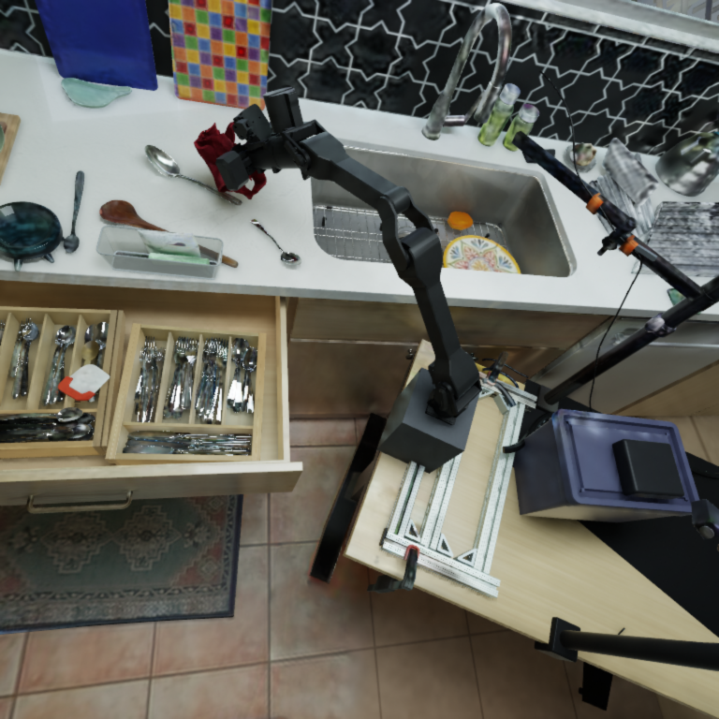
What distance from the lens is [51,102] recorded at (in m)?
1.107

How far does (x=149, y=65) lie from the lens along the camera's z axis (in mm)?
1149

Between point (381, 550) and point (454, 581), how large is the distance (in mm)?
174

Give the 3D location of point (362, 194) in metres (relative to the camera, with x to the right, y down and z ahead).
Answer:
(0.005, -0.273, 0.773)

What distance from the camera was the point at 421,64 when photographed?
126.7cm

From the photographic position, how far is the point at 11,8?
1.070 metres

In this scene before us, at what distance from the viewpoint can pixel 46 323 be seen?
1024 millimetres

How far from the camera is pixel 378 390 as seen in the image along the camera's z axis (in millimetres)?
1644

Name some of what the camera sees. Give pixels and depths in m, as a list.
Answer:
- silver serving spoon (155, 155): 1.076 m
- cutlery trays (163, 377): 1.029 m
- shiny metal vessel (682, 170): 1.509 m

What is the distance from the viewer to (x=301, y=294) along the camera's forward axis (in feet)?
3.465

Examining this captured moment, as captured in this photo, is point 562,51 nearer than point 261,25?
No

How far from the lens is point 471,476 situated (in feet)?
3.758

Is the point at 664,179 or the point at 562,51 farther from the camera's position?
the point at 664,179

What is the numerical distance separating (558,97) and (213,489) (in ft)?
4.731

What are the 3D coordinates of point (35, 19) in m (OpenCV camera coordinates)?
(-0.757, -0.794, 1.092)

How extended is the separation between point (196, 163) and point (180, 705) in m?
1.520

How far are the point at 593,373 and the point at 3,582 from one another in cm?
176.9

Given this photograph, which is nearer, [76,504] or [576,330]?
[576,330]
